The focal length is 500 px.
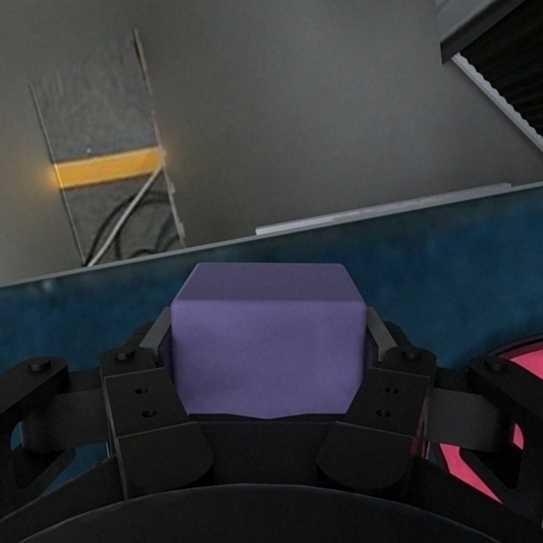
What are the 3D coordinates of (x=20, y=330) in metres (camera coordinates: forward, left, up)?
(0.267, 0.133, -0.031)

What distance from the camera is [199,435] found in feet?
0.25

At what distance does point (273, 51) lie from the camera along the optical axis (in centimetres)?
90.0

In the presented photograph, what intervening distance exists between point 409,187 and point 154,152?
0.48 metres

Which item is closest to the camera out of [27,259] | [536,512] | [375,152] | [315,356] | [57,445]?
[536,512]

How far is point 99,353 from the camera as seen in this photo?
0.879ft

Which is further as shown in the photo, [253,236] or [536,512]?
[253,236]

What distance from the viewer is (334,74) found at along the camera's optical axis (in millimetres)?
906

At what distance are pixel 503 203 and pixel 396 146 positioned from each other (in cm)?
72.6

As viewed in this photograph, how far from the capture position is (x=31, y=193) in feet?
3.20

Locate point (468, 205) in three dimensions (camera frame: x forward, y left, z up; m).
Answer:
(0.243, -0.095, 0.032)

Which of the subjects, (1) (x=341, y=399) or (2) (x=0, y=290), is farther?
(2) (x=0, y=290)

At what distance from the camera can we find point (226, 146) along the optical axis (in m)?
0.94

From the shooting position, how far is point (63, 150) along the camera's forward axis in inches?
37.57

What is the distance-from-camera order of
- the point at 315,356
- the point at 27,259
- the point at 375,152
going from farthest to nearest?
the point at 27,259
the point at 375,152
the point at 315,356

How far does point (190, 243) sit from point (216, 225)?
63 mm

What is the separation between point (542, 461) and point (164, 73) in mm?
944

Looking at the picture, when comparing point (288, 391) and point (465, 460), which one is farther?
point (288, 391)

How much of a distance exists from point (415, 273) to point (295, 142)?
0.72m

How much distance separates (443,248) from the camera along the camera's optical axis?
0.25 meters

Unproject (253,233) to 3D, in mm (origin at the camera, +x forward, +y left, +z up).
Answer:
(978, 34, 73)

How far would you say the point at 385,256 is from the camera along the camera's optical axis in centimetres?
25.0

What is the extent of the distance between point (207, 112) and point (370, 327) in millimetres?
856
